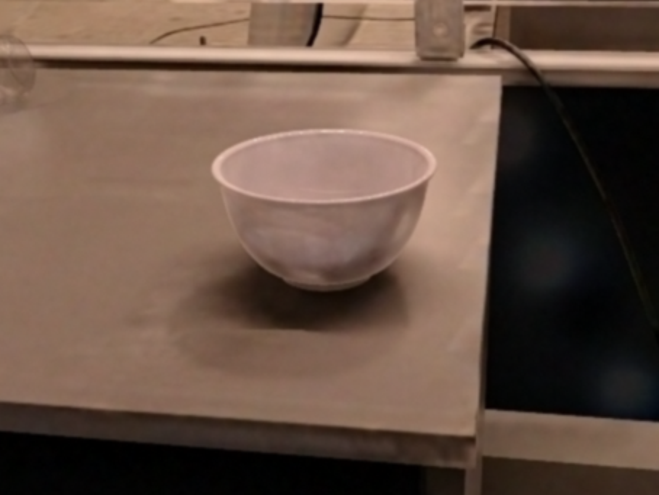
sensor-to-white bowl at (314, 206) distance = 584 millimetres
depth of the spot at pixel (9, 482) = 906 millimetres
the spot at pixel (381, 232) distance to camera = 605 millimetres
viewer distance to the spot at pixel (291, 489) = 892 millimetres
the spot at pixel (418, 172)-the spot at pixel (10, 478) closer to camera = the spot at pixel (418, 172)
